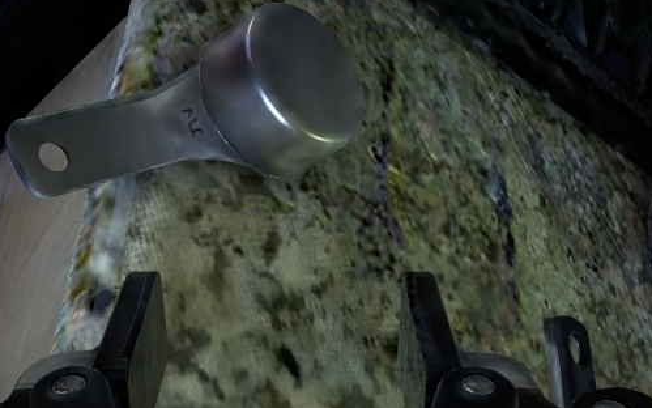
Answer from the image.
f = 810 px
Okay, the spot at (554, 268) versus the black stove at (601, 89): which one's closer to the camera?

spot at (554, 268)

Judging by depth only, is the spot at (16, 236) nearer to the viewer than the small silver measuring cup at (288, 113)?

No.

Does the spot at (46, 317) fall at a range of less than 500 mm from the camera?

Yes.

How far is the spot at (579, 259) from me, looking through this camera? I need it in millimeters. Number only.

414

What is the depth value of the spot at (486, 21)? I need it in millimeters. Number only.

415

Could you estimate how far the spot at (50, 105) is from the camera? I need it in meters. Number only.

0.389

